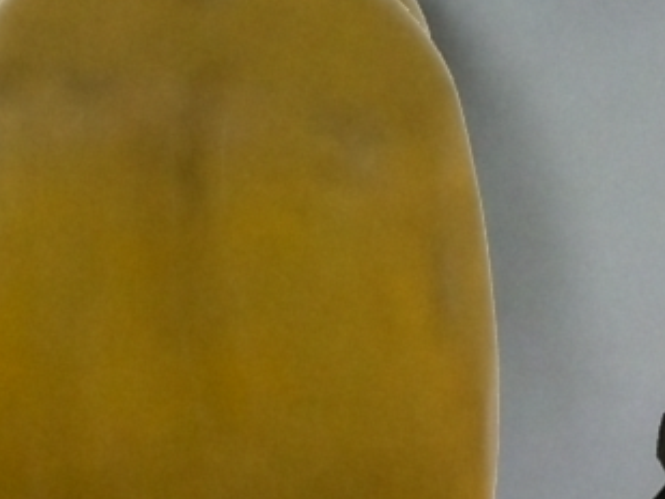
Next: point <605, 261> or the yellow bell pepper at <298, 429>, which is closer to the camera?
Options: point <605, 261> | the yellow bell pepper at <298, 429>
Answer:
the yellow bell pepper at <298, 429>
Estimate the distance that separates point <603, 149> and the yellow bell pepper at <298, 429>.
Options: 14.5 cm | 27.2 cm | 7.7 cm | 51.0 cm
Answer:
7.7 cm
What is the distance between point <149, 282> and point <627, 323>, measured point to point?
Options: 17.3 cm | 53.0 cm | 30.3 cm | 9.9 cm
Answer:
9.9 cm
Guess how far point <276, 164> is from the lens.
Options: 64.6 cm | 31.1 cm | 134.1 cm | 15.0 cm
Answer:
15.0 cm
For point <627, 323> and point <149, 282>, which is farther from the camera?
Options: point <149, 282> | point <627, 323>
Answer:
point <627, 323>
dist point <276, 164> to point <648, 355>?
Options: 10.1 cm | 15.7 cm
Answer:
10.1 cm
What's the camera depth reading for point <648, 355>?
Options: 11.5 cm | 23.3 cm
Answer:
23.3 cm
